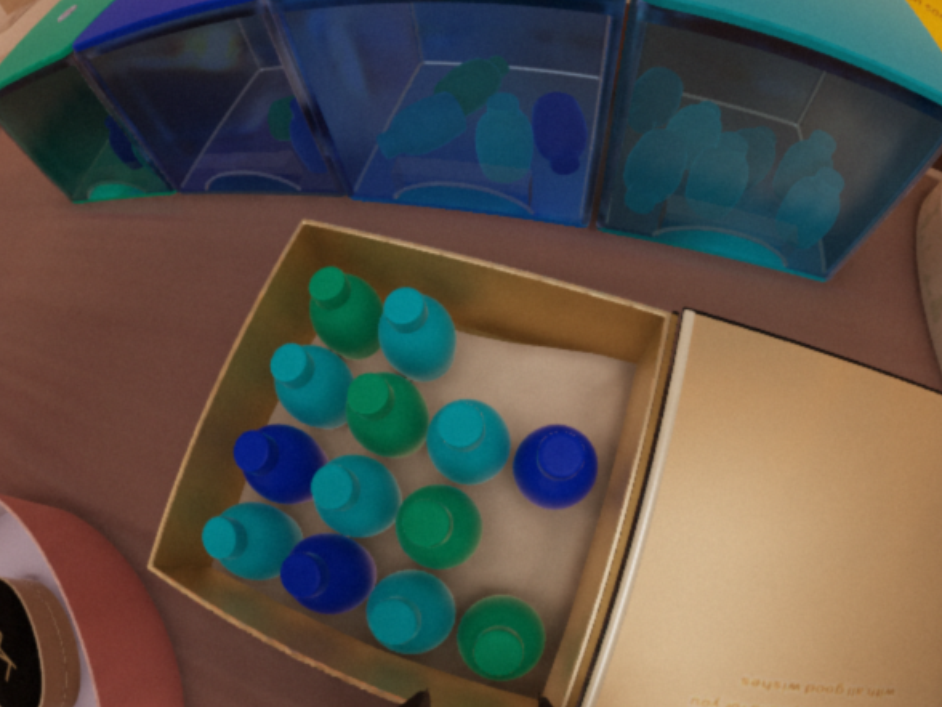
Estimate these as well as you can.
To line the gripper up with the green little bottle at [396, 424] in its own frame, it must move 5.9 cm up.
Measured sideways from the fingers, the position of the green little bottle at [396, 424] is 2.9 cm left.
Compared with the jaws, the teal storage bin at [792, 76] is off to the right.
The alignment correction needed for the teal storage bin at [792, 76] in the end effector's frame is 9.1 cm right and 16.1 cm up.
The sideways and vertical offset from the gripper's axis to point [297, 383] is 6.1 cm left and 7.0 cm up.
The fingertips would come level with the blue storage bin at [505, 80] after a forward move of 4.4 cm.
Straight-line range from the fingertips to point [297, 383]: 10.5 cm.
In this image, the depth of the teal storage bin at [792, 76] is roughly 12.0 cm.
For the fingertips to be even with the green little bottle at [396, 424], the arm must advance 5.3 cm.
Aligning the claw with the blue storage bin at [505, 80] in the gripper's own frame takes 0.3 cm right and 17.2 cm up.
